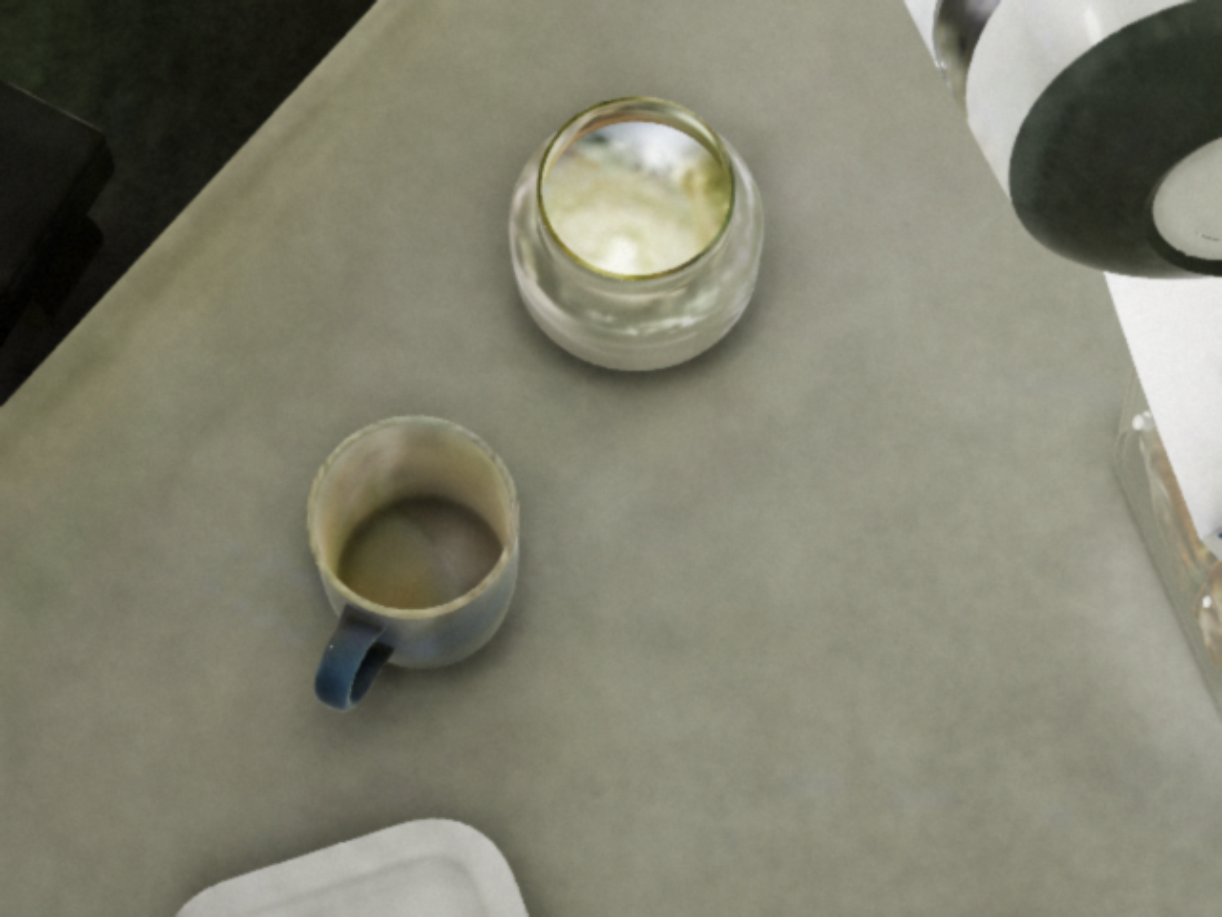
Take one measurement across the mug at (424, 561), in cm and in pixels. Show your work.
Actual span ≈ 5.9 cm
Edge pixels: (319, 566), (519, 557)
Apparent span = √((519 - 319)² + (566 - 557)²) = 200 px
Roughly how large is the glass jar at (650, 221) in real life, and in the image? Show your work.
Actual span ≈ 8.3 cm
Edge pixels: (542, 330), (729, 143)
Apparent span = √((729 - 542)² + (330 - 143)²) = 264 px
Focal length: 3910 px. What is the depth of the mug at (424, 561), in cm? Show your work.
Depth = focal length × actual span / apparent span = 3910 × 5.9 / 200 = 115.3 cm
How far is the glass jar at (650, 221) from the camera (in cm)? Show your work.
Depth = focal length × actual span / apparent span = 3910 × 8.3 / 264 = 122.9 cm
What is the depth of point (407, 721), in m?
1.176
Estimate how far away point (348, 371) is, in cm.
121.3
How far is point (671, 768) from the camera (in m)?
1.171
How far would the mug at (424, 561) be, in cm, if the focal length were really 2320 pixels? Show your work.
Depth = focal length × actual span / apparent span = 2320 × 5.9 / 200 = 68.4 cm
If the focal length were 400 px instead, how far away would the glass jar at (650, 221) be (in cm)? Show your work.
Depth = focal length × actual span / apparent span = 400 × 8.3 / 264 = 12.6 cm
